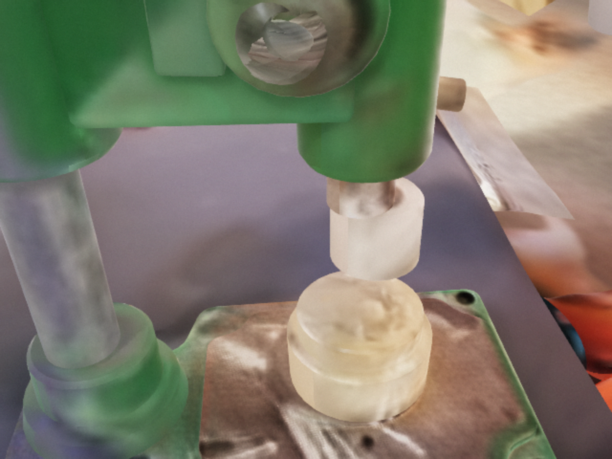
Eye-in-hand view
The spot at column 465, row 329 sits 0.30 meters from the camera.
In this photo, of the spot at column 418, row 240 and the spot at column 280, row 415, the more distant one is the spot at column 280, row 415.
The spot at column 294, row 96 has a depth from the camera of 0.17 meters.
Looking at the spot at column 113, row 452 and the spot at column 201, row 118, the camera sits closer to the spot at column 201, row 118.
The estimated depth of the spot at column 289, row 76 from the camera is 0.16 meters.
